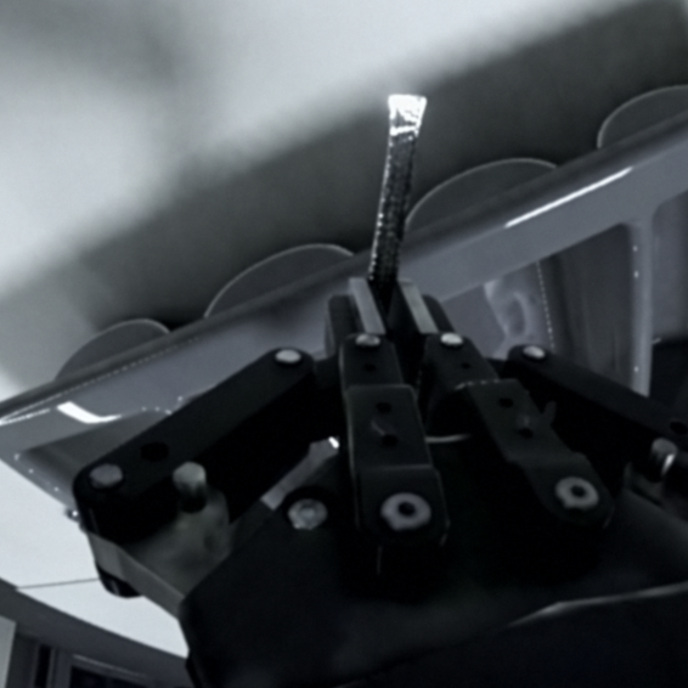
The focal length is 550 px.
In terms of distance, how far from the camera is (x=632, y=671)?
0.033 m

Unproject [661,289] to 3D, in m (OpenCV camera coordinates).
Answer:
(0.261, -0.035, 0.403)

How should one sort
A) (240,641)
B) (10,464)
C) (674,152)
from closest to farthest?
(240,641) → (674,152) → (10,464)

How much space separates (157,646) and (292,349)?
114.3 centimetres

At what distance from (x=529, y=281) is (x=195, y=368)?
236 millimetres

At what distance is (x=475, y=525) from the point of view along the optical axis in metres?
0.080

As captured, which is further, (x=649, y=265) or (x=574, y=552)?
(x=649, y=265)

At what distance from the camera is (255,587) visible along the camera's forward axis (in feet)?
0.226

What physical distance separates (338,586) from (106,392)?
22.1 centimetres

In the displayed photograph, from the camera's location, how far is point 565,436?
11.1cm

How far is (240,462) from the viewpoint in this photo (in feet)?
0.332

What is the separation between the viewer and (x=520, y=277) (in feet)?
1.203

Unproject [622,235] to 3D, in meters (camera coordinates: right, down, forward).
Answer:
(0.135, -0.047, 0.239)

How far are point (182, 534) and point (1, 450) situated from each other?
27.7 centimetres

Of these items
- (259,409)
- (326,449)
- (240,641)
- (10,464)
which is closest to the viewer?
(240,641)

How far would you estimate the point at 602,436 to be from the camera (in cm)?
10.8

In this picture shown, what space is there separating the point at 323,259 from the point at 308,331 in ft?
0.233

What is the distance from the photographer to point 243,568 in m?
0.072

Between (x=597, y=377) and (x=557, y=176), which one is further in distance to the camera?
(x=557, y=176)

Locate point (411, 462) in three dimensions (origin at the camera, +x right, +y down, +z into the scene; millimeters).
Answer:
(10, 18, 83)

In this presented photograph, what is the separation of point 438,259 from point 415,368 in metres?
0.097

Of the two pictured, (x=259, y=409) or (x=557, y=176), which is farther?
(x=557, y=176)

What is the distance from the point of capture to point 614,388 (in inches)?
4.39
